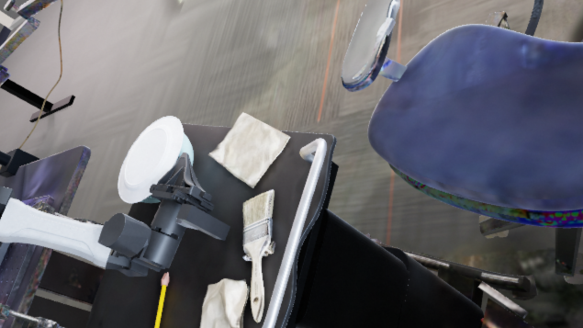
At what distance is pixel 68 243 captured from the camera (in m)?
0.873

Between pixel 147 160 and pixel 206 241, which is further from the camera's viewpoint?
pixel 147 160

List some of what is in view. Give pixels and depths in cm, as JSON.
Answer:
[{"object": "office chair", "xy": [495, 123], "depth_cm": 89.0}, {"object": "white plate", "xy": [163, 155], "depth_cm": 98.3}, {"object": "paintbrush", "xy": [256, 224], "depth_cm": 82.7}, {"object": "beige cloth", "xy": [241, 142], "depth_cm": 97.3}, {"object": "yellow pencil", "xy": [162, 294], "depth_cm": 91.0}]

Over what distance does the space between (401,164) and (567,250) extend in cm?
43.8

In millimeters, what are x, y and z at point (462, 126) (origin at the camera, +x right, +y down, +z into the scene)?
(302, -67, 925)

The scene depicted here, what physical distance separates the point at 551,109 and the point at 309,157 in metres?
0.396

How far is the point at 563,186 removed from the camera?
2.502 ft

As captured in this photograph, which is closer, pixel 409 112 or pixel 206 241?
pixel 206 241

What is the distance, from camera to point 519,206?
2.670 ft

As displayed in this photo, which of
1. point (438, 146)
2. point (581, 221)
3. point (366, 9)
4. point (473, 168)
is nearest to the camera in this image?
point (581, 221)

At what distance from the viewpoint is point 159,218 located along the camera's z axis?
2.874 feet

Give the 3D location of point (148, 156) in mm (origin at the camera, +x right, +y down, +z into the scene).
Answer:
(-279, -14, 1019)

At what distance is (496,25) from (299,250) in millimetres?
847

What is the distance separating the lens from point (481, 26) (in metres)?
1.008

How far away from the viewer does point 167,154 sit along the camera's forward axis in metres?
0.981

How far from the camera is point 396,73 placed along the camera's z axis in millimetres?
1058

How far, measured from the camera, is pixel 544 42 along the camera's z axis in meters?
0.898

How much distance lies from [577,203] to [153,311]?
704 millimetres
